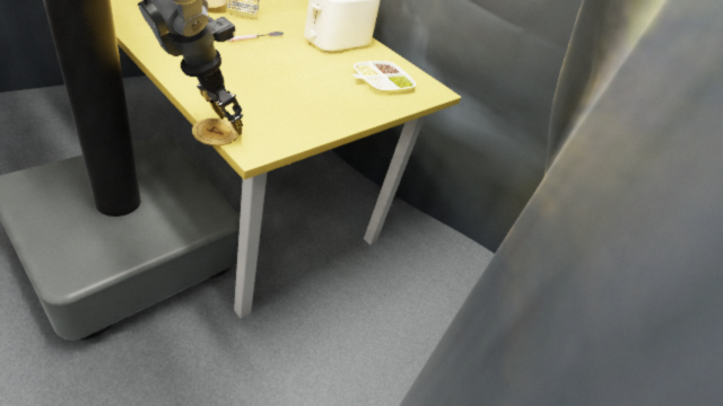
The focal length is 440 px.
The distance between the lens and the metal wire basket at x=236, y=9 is one hundred forty-three centimetres.
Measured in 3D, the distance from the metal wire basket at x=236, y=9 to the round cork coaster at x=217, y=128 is sixty-four centimetres.
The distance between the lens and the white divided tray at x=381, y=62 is one hundred forty-two centimetres.
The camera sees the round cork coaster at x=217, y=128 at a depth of ninety-nine centimetres.
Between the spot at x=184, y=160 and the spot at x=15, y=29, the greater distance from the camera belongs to the spot at x=15, y=29.
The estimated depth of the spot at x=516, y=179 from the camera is one hundred seventy-seven centimetres.
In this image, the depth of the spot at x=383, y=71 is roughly one hundred thirty-eight centimetres.
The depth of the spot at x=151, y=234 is one hundred thirty-four centimetres.
